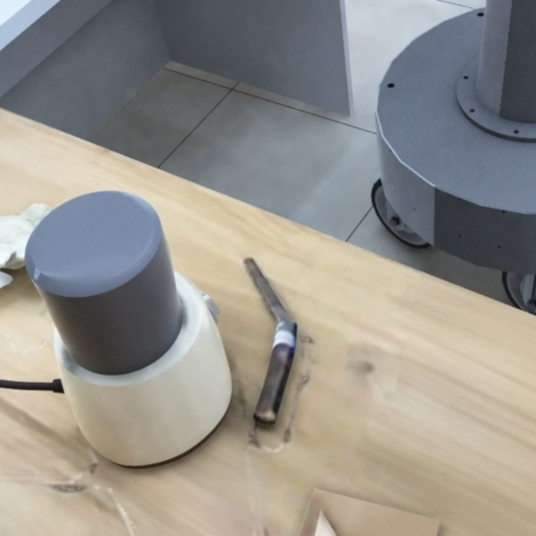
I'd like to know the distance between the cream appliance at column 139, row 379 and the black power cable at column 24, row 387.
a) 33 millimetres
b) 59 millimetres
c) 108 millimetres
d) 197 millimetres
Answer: c)
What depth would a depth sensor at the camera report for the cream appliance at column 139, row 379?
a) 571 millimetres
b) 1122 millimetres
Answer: a)
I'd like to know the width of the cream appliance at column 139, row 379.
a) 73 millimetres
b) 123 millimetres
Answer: b)
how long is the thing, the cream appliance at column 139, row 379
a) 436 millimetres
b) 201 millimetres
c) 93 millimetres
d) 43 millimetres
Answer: b)
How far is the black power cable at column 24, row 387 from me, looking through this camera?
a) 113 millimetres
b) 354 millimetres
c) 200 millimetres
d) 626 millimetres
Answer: d)
